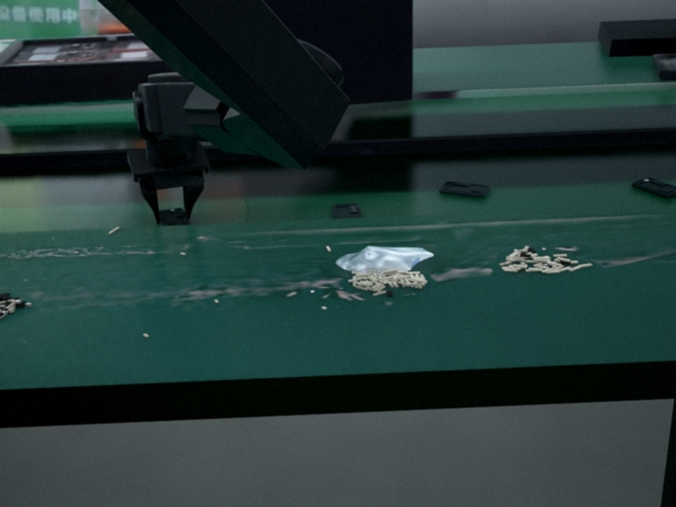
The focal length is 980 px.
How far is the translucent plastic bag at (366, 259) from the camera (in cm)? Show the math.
Real size: about 10.0 cm
Edges: (338, 258), (419, 261)
Size in pixels = sqrt((419 - 338)^2 + (261 - 258)^2) = 81 px
Depth = focal length * real size / size in pixels = 980 * 10.0 / 81 = 121.0 cm
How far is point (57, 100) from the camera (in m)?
1.949
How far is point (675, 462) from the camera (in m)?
1.475
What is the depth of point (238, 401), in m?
0.970
